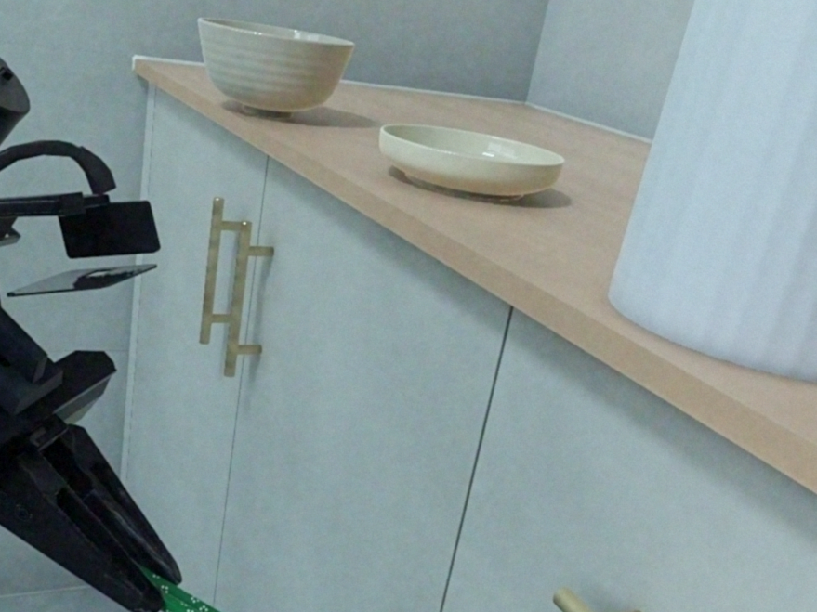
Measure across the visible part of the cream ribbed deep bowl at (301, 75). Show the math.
Physical span ~ 12.5 cm
Edge pixels: (204, 60), (339, 83)
Span in pixels = sqrt((339 - 204)**2 + (83 - 60)**2) = 137 px
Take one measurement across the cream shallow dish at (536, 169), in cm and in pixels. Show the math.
Physical span ~ 13.1 cm
Edge pixels: (380, 149), (558, 179)
Span in pixels = sqrt((558 - 380)**2 + (179 - 149)**2) = 181 px
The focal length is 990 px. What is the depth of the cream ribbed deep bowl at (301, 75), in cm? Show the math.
Distance from the camera = focal length * physical span / span in pixels = 990 * 12.5 / 137 = 90.3 cm
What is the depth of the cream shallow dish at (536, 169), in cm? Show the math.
Distance from the camera = focal length * physical span / span in pixels = 990 * 13.1 / 181 = 71.7 cm
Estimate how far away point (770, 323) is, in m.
0.425
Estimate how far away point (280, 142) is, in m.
0.812
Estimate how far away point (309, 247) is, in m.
0.816
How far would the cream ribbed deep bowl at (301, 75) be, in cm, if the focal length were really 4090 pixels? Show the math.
Distance from the camera = focal length * physical span / span in pixels = 4090 * 12.5 / 137 = 373.2 cm
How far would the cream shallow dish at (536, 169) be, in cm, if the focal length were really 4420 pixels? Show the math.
Distance from the camera = focal length * physical span / span in pixels = 4420 * 13.1 / 181 = 319.9 cm
